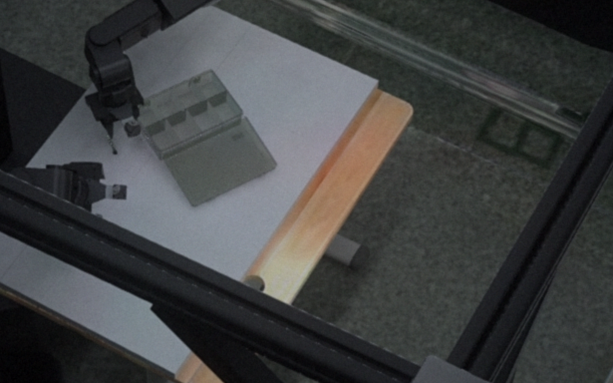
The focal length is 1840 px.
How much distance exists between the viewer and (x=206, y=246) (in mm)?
3573

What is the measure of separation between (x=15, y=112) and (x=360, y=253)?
0.86 metres

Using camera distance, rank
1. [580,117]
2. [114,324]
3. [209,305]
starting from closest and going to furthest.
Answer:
[209,305] < [114,324] < [580,117]

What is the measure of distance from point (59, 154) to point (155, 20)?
1.140 ft

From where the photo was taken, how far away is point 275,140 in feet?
12.23

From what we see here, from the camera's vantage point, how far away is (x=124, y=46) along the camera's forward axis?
356.4 cm

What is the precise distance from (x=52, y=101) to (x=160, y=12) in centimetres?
74.0

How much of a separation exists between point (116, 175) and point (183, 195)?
0.14m

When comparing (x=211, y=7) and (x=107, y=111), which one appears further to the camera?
(x=211, y=7)

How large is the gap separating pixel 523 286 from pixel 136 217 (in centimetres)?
190.9

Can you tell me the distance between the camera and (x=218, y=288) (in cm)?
176.6

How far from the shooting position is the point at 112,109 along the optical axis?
3.57 meters

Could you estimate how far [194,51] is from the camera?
3848 millimetres

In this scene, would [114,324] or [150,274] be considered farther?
[114,324]

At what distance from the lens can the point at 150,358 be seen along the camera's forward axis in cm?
342.7

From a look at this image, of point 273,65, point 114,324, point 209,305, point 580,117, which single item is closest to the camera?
point 209,305

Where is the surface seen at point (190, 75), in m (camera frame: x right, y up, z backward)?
(-0.239, 0.240, -3.812)

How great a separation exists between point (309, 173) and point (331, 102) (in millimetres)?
185

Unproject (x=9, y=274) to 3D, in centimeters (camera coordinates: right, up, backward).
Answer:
(-56.7, -15.9, -351.7)

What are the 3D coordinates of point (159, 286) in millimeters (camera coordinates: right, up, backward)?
(-140, -91, -1760)

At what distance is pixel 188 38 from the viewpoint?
3867mm

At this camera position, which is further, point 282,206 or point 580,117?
point 580,117

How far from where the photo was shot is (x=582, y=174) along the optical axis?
73.46 inches
